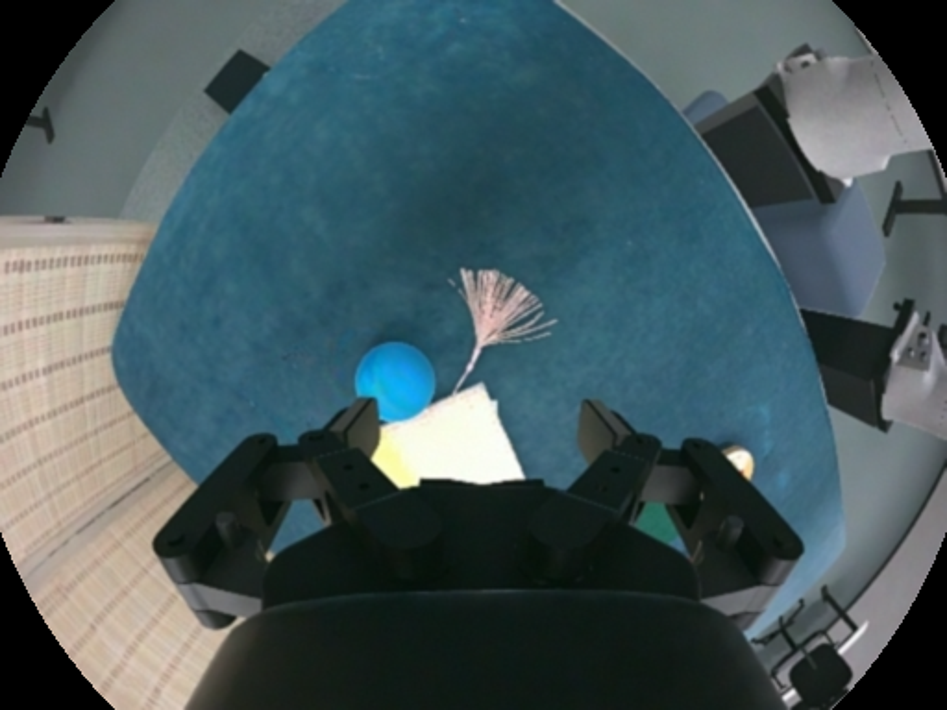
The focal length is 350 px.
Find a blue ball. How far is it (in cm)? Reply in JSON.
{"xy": [400, 374], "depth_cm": 24.4}
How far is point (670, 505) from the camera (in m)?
0.093
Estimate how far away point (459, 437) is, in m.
0.310
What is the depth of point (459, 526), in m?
0.064
